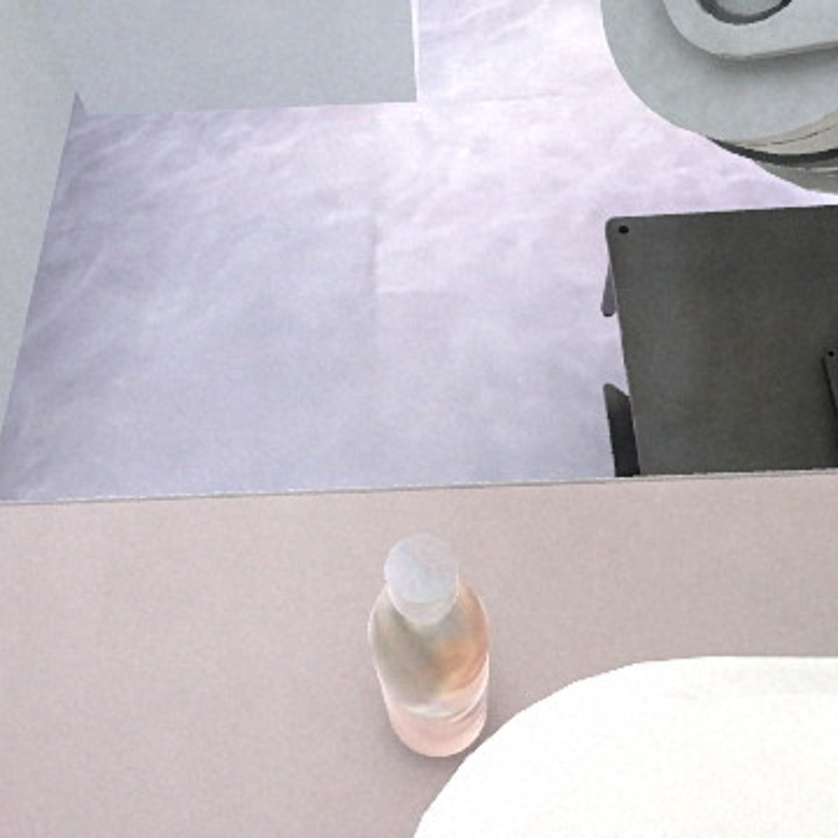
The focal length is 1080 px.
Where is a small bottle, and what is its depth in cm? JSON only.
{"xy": [431, 604], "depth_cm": 32.6}
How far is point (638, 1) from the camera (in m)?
0.21
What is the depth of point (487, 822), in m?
0.14
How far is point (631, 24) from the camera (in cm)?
21.6
